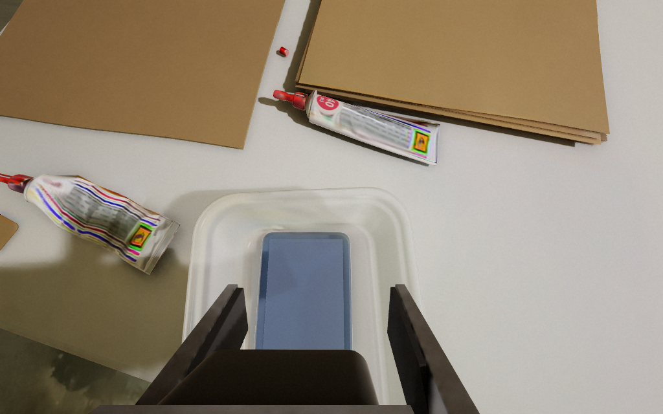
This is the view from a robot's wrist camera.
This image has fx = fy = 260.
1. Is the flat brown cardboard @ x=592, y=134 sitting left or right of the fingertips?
right
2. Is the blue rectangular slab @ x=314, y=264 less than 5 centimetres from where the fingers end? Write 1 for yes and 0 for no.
0
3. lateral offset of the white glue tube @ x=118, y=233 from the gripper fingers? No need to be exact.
left: 15 centimetres
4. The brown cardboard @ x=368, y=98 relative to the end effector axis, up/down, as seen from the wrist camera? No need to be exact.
up: 10 centimetres
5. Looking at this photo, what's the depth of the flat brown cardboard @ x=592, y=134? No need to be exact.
about 21 centimetres
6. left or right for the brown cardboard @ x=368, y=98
right
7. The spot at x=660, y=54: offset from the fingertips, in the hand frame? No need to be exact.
right: 32 centimetres, then up: 14 centimetres, then forward: 18 centimetres
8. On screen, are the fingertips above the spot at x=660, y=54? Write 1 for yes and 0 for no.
0
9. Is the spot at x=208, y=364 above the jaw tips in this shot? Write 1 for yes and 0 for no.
0
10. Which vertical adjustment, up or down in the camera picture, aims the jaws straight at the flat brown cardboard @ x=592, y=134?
up
